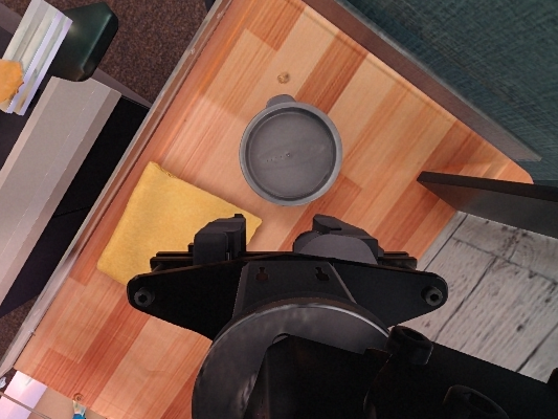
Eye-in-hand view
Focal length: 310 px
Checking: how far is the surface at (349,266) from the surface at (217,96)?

193 millimeters

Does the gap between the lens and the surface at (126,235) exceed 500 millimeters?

nope

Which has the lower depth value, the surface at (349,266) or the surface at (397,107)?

the surface at (349,266)

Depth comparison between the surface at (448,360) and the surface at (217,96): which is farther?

the surface at (217,96)

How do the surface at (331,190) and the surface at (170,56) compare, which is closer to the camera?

the surface at (331,190)

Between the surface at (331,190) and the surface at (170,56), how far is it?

648 millimeters

